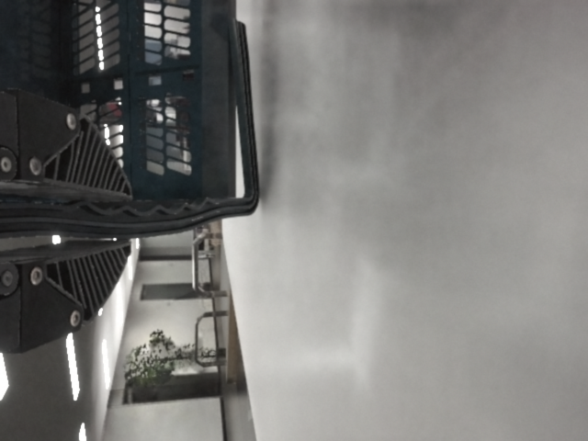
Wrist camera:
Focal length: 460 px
[request] Estimate the distance between the camera and the dark crate seen at (218, 49).
[reply] 293 millimeters
[request] Can you measure the spot at pixel (119, 227) to the dark crate seen at (218, 49)?
[reply] 154 millimeters
[request] How far away from the viewer does the spot at pixel (19, 223) sit?
[reply] 155 millimeters
[request] Report the depth value at the spot at pixel (271, 30).
[reply] 254 millimeters
[request] which of the spot at pixel (194, 217) and the spot at pixel (119, 258) does the camera see from farther away
[reply] the spot at pixel (194, 217)
